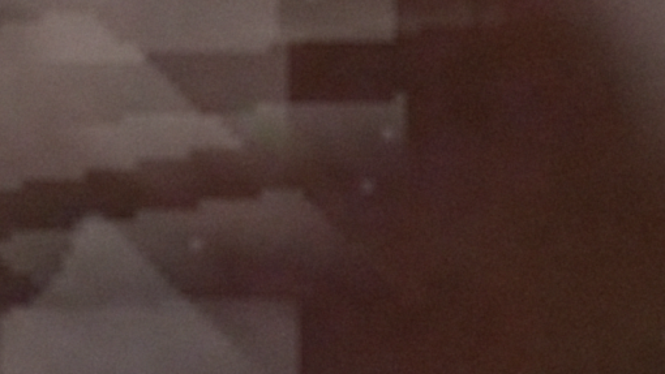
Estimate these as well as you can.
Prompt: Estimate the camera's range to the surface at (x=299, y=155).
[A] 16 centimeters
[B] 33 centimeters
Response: A

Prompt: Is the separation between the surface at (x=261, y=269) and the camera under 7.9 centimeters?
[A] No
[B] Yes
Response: A

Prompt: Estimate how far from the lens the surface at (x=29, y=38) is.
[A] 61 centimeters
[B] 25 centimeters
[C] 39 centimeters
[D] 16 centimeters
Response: D

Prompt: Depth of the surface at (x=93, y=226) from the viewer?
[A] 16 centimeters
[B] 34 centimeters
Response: A

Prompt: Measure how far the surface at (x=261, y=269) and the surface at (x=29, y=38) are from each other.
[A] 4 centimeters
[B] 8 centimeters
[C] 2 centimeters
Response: A

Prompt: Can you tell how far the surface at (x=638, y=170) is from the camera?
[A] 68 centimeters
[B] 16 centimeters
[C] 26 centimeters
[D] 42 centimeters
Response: B

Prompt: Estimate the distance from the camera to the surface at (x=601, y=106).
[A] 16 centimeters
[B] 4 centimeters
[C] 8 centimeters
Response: A

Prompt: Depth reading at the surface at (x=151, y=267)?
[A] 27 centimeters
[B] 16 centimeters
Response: B

